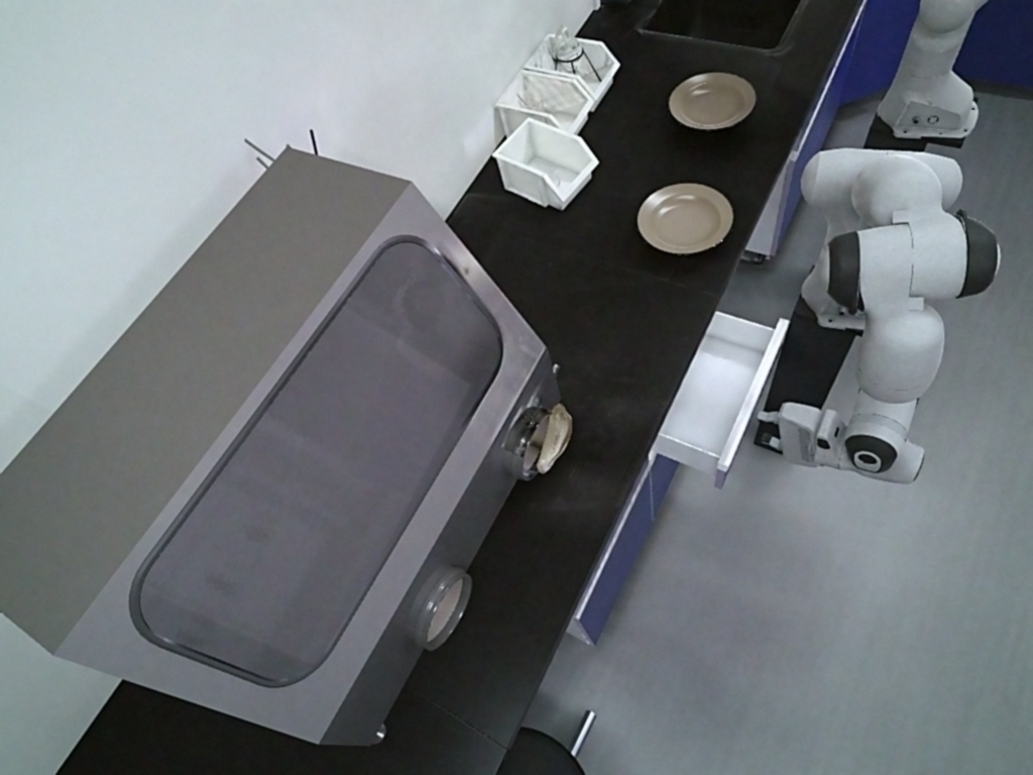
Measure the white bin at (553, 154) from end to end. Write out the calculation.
Physical size ≈ 24.7 cm
Edge pixels: (501, 144), (586, 182)
Size in pixels = √((586 − 501)² + (182 − 144)²) = 93 px
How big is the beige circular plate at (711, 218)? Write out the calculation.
Physical size ≈ 22.7 cm
Edge pixels: (636, 219), (734, 219)
Size in pixels = 734 − 636 = 98 px
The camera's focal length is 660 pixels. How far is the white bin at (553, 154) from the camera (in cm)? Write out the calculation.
Distance = focal length × physical size ÷ size in pixels = 660 × 24.7 ÷ 93 = 175.3 cm
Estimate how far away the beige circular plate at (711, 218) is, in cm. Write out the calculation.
Distance = focal length × physical size ÷ size in pixels = 660 × 22.7 ÷ 98 = 152.9 cm
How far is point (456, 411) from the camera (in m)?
1.11
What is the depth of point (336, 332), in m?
0.94
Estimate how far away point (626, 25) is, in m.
2.06
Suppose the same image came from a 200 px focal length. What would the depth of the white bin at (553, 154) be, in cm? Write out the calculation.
Distance = focal length × physical size ÷ size in pixels = 200 × 24.7 ÷ 93 = 53.1 cm
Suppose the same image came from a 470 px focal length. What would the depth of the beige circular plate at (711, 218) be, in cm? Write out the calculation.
Distance = focal length × physical size ÷ size in pixels = 470 × 22.7 ÷ 98 = 108.9 cm
